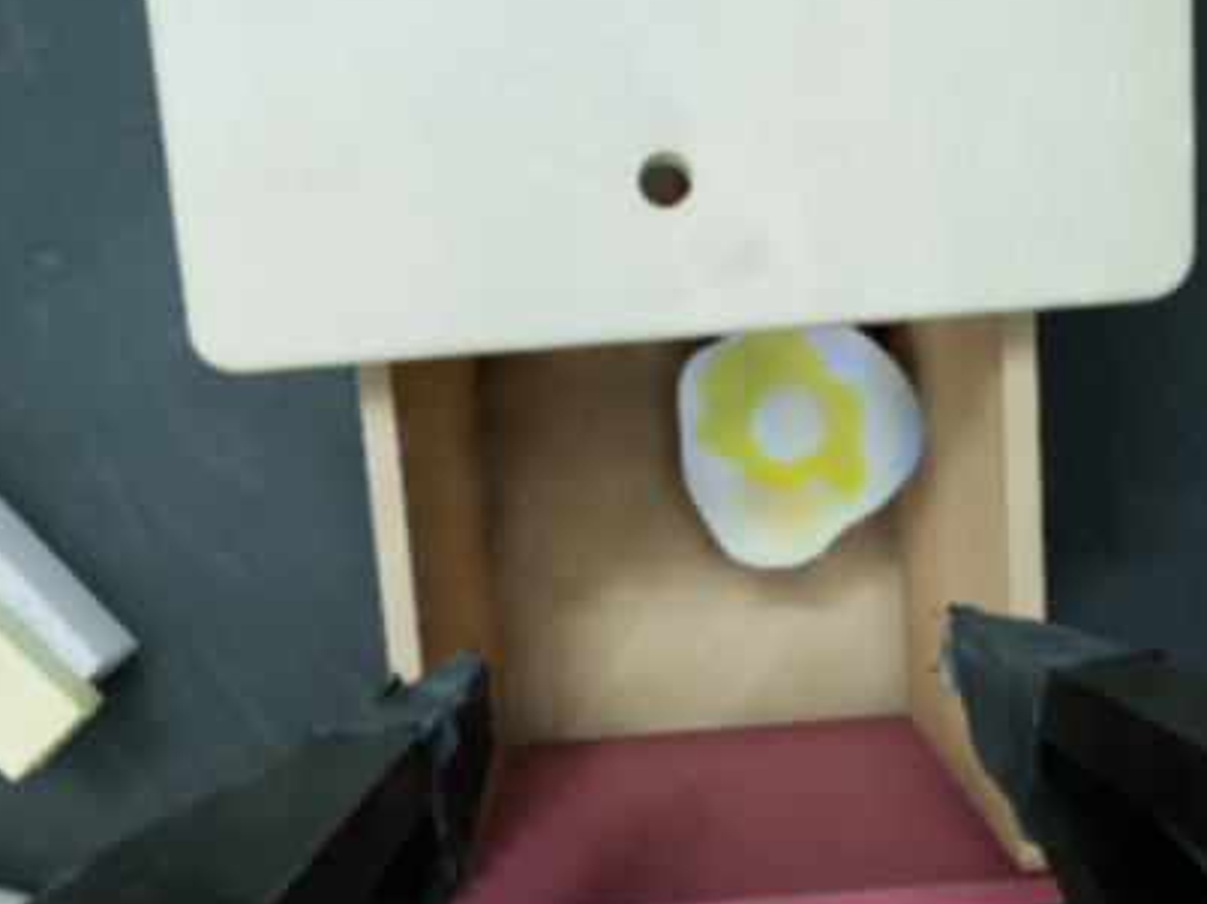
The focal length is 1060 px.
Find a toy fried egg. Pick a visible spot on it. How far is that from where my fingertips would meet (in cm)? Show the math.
Where the fingertips would meet: at (708, 652), depth: about 14.7 cm
Toy fried egg: at (803, 397), depth: about 22.9 cm
Forward = object depth - fingertip depth = 22.9 - 14.7 = 8.2 cm
Right of the fingertips: about 2.5 cm
Down from the fingertips: about -4.3 cm
Distance = sqrt(forward^2 + right^2 + down^2) = sqrt(8.2^2 + 2.5^2 + (-4.3)^2) = 9.6 cm
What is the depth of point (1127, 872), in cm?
11.3
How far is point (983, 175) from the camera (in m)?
0.155
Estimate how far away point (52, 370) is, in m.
0.269
